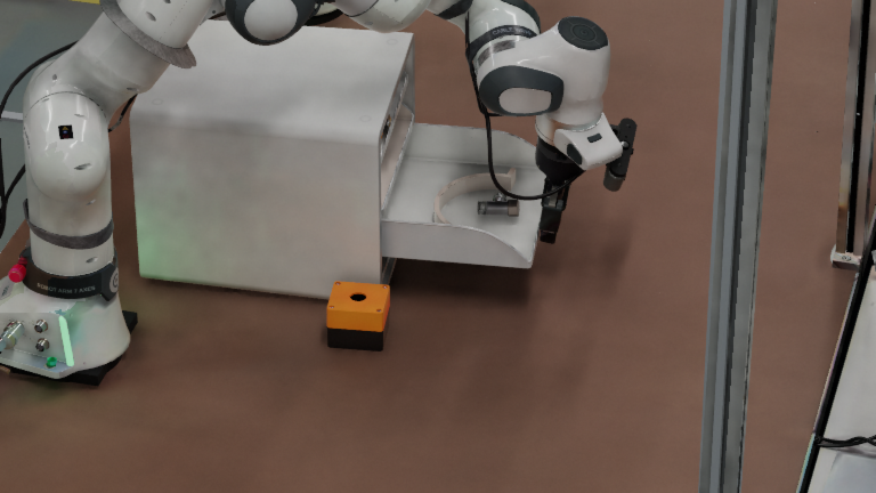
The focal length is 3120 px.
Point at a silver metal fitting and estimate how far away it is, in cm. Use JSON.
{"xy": [487, 207], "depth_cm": 441.0}
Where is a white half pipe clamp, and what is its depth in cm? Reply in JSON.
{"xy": [454, 187], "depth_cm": 445.2}
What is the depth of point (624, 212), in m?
4.604
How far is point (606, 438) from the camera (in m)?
4.122
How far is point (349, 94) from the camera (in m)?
4.300
